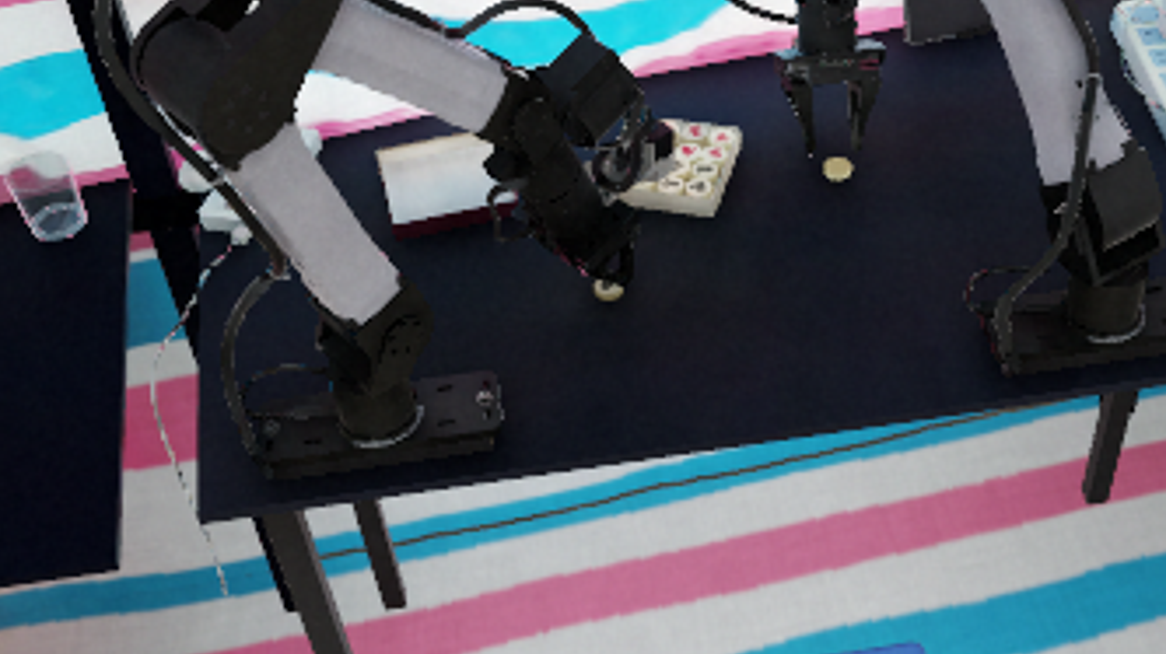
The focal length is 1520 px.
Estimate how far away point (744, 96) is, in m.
1.597
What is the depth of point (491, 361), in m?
1.339
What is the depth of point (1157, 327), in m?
1.295
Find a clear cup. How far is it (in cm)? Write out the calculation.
Pixel: (57, 215)
Opposite edges: (28, 154), (69, 237)
Size in pixels = √((69 - 28)² + (237 - 154)²) = 93 px
Real size ≈ 8.9 cm
Distance = focal length × real size / size in pixels = 1520 × 8.9 / 93 = 145.5 cm
